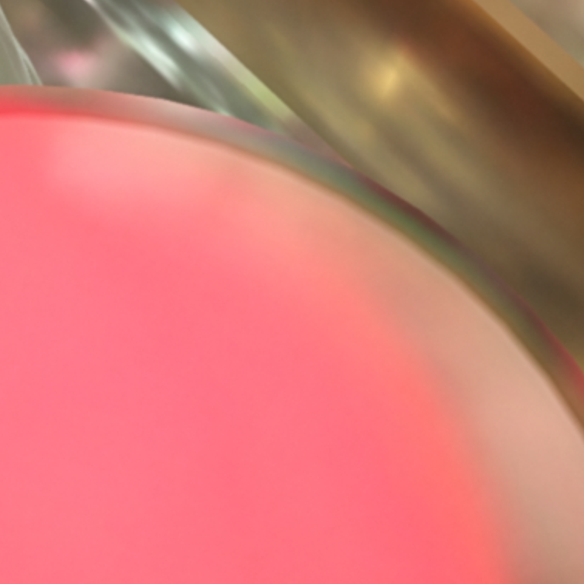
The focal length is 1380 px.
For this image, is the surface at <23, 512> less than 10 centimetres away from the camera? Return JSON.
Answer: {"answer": true}
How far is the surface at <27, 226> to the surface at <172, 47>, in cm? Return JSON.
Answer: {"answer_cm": 12.8}
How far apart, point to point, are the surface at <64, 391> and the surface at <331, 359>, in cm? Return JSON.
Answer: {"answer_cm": 1.5}
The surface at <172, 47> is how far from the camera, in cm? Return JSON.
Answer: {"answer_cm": 19.9}
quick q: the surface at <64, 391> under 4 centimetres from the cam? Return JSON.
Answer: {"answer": false}
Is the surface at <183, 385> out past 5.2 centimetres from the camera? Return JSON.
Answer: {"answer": true}
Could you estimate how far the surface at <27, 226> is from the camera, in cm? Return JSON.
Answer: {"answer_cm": 7.5}
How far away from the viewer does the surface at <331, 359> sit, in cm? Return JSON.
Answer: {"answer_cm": 7.5}
